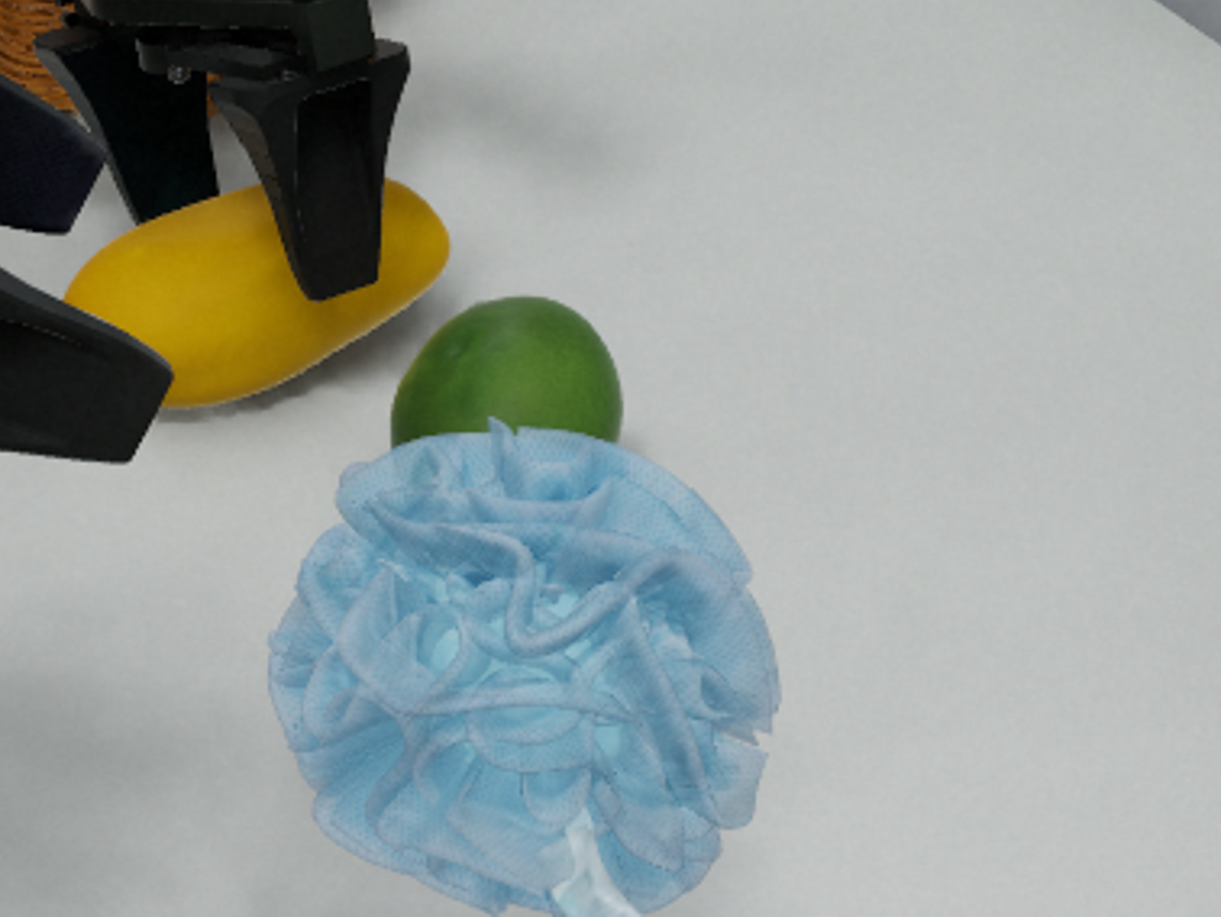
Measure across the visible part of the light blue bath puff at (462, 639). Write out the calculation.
True size ≈ 12.4 cm
Endpoints: (300, 569), (761, 770)
Apparent size = √((761 − 300)² + (770 − 569)²) = 503 px
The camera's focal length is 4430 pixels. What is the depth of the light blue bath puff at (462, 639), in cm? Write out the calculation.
Depth = focal length × true size ÷ apparent size = 4430 × 12.4 ÷ 503 = 109.2 cm
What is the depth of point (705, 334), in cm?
135.1
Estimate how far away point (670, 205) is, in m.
1.421
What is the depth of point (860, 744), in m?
1.167
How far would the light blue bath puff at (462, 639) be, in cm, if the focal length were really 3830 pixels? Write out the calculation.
Depth = focal length × true size ÷ apparent size = 3830 × 12.4 ÷ 503 = 94.4 cm
